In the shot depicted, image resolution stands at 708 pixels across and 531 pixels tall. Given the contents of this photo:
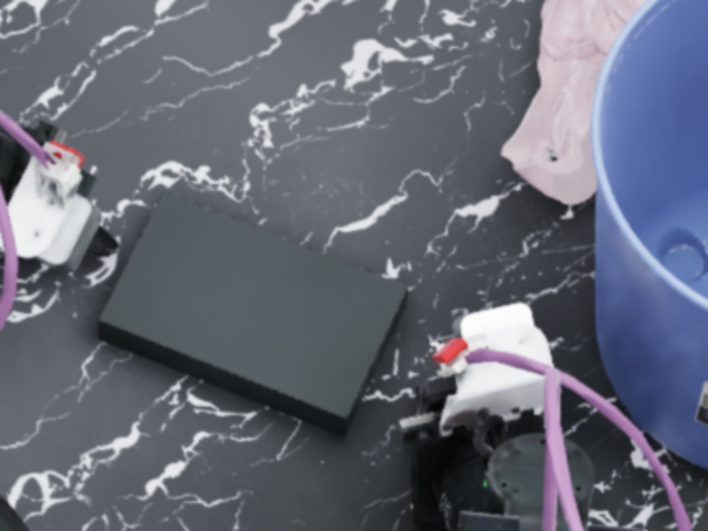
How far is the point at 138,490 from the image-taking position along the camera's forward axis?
7.767 feet

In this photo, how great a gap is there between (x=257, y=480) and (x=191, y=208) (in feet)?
0.567

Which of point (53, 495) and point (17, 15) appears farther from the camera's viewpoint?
point (17, 15)

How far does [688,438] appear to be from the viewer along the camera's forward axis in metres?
2.325

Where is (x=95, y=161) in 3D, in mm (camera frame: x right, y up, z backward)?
(-158, 63, -2469)

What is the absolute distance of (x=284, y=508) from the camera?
2.366 meters

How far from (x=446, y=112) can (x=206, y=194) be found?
159mm

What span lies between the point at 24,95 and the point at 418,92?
243 mm

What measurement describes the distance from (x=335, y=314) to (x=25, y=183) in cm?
23.0

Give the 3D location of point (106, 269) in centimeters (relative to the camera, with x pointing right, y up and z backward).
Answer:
(-14.8, -0.2, -243.5)

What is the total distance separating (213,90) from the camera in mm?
2497

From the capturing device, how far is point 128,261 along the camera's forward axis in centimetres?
240.6

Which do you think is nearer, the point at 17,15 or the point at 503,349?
the point at 503,349

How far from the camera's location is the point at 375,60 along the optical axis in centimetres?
251.2

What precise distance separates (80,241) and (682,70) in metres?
0.357

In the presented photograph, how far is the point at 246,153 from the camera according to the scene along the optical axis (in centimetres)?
247.7

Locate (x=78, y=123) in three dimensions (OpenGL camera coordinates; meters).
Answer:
(-0.168, 0.087, -2.481)

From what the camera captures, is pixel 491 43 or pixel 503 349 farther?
pixel 491 43

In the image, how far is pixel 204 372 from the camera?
2.388m

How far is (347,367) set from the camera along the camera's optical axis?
238.0cm

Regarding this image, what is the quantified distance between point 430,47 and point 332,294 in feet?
0.659
